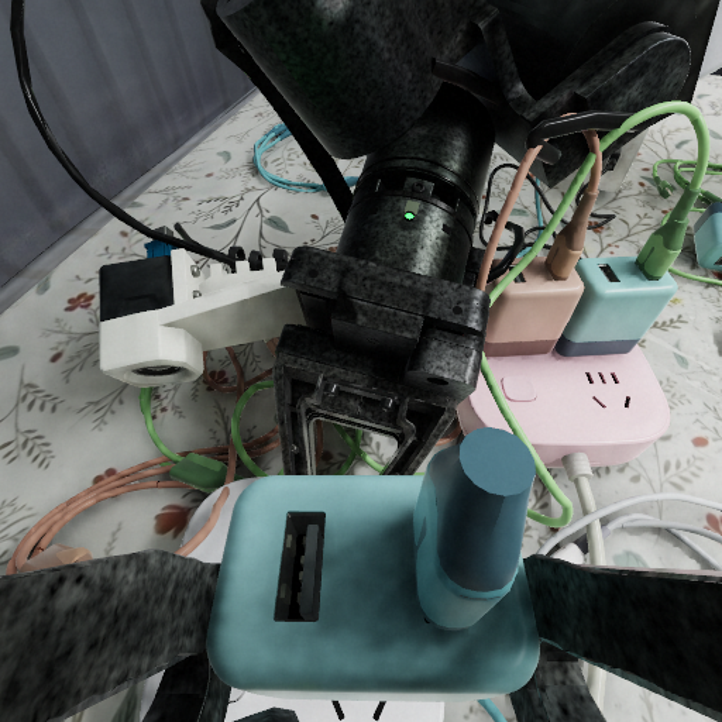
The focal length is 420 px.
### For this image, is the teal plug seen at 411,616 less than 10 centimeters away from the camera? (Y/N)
Y.

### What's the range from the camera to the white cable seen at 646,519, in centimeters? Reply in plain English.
The estimated depth of the white cable seen at 646,519 from the camera is 19.2 centimeters.

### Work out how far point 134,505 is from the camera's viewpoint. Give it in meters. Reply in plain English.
Along the camera's viewing axis, point 134,505 is 0.202 meters out.

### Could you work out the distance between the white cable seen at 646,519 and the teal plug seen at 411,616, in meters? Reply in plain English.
The real-world distance between the white cable seen at 646,519 and the teal plug seen at 411,616 is approximately 0.194 meters.

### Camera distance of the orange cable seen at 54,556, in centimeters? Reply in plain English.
In camera coordinates, the orange cable seen at 54,556 has a depth of 15.0 centimeters.

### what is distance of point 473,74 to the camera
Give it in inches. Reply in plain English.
The depth of point 473,74 is 6.1 inches.

